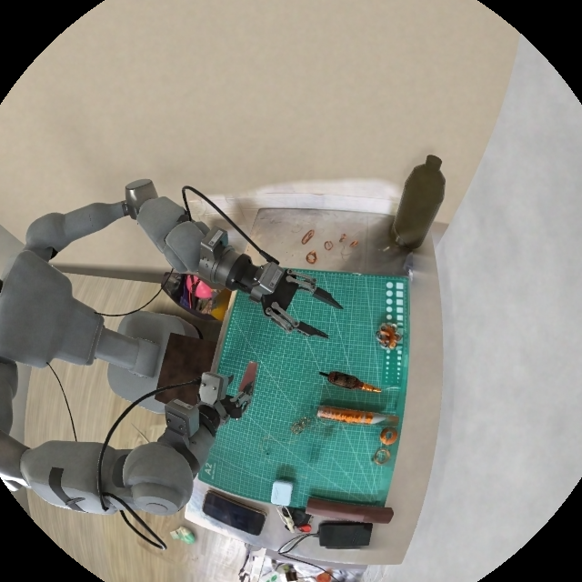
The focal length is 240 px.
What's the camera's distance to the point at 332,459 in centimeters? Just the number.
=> 42.7
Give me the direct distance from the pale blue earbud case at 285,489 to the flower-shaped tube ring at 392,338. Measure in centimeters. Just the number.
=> 42.3
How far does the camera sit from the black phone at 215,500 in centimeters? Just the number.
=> 39.7
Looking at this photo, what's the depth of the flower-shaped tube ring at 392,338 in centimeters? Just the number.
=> 50.8
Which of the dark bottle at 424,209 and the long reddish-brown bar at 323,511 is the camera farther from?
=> dark bottle
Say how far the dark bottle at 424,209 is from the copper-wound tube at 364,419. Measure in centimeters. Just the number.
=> 48.5
